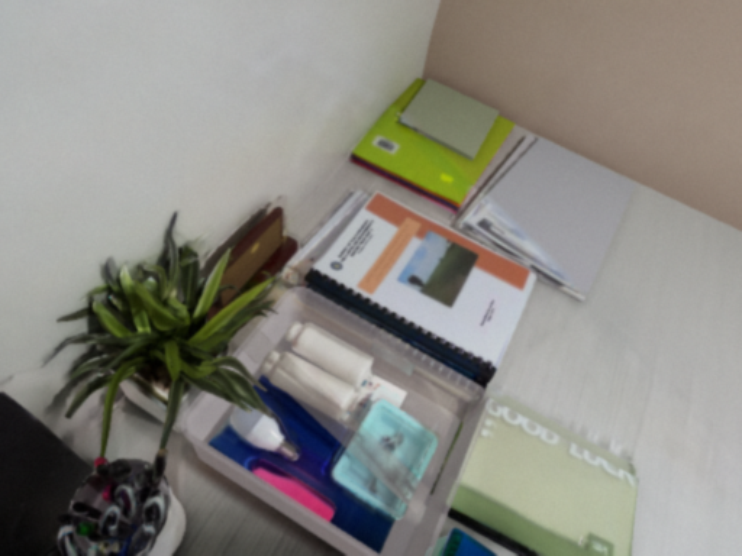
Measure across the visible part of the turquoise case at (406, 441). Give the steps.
Physical span ≈ 9.6 cm
Opposite edges: (365, 416), (431, 457)
Apparent span = √((431 − 365)² + (457 − 416)²) = 78 px
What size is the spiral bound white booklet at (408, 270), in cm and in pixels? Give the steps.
Physical span ≈ 30.4 cm
Opposite edges: (340, 233), (514, 328)
Apparent span = √((514 − 340)² + (328 − 233)²) = 198 px
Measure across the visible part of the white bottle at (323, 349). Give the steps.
Physical span ≈ 13.3 cm
Opposite edges: (287, 329), (373, 377)
Apparent span = √((373 − 287)² + (377 − 329)²) = 98 px
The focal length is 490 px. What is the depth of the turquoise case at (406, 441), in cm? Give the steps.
Depth = focal length × physical span ÷ apparent span = 490 × 9.6 ÷ 78 = 60.3 cm
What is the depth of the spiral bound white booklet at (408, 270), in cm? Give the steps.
Depth = focal length × physical span ÷ apparent span = 490 × 30.4 ÷ 198 = 75.2 cm
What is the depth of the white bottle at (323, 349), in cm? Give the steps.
Depth = focal length × physical span ÷ apparent span = 490 × 13.3 ÷ 98 = 66.5 cm
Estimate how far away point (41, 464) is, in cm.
43.3
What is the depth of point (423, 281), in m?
0.75
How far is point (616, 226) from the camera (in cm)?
91.8
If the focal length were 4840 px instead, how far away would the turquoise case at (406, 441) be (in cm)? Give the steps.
Depth = focal length × physical span ÷ apparent span = 4840 × 9.6 ÷ 78 = 595.7 cm
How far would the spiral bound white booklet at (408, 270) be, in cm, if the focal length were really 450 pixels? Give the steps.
Depth = focal length × physical span ÷ apparent span = 450 × 30.4 ÷ 198 = 69.1 cm
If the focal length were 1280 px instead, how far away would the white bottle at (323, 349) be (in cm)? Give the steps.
Depth = focal length × physical span ÷ apparent span = 1280 × 13.3 ÷ 98 = 173.7 cm
